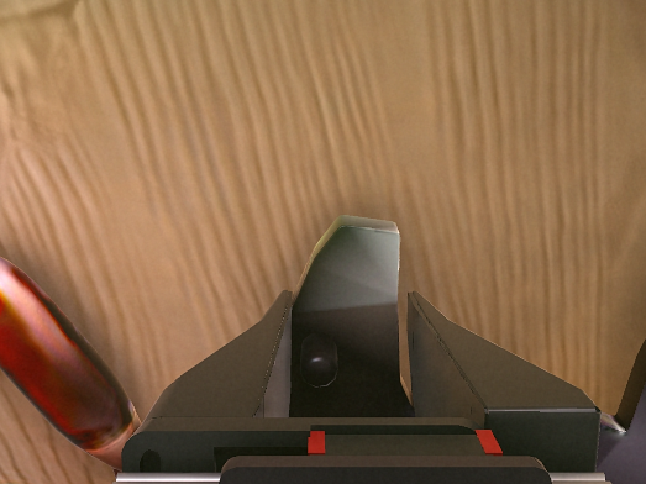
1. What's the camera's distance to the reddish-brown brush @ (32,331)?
195mm.
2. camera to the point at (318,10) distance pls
178mm.
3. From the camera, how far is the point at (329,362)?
174mm.
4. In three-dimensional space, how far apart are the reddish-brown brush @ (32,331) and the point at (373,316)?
98mm.
